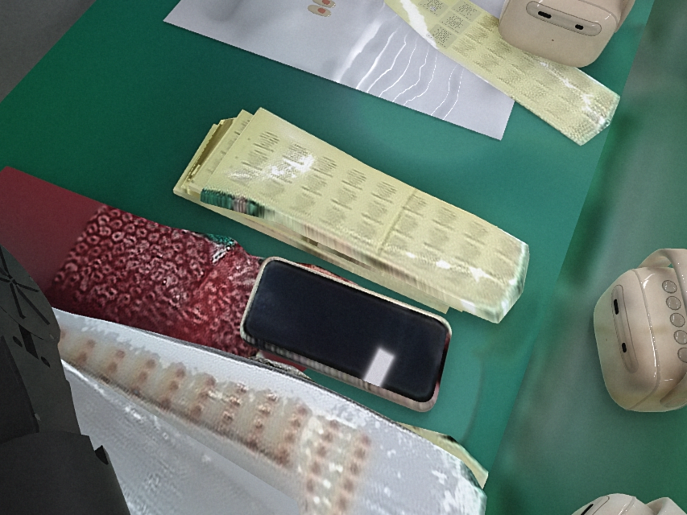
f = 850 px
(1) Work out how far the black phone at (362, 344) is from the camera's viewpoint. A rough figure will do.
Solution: 68 centimetres
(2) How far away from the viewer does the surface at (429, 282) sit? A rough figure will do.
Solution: 70 centimetres
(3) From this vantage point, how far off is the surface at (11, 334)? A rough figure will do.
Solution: 36 centimetres
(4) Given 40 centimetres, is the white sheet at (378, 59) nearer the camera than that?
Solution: no
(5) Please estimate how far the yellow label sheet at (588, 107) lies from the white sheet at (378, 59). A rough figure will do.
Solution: 21 centimetres
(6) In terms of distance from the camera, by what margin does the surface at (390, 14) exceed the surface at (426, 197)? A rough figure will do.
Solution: 13 centimetres
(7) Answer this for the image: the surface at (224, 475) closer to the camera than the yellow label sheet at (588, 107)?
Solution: yes
